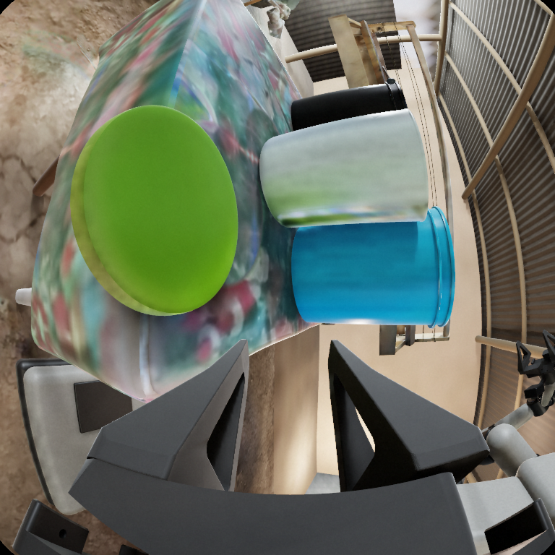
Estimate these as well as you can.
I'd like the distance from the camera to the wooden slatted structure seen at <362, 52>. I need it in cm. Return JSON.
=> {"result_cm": 52.7}
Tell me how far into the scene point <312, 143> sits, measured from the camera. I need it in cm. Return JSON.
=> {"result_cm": 24.5}
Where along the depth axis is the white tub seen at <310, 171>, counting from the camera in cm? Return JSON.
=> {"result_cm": 24.9}
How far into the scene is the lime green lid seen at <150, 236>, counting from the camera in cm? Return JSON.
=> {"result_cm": 12.8}
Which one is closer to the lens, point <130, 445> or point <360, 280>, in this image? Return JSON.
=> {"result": "point <130, 445>"}
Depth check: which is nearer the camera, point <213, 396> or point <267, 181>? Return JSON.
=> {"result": "point <213, 396>"}
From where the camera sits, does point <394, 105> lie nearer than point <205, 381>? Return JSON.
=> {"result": false}
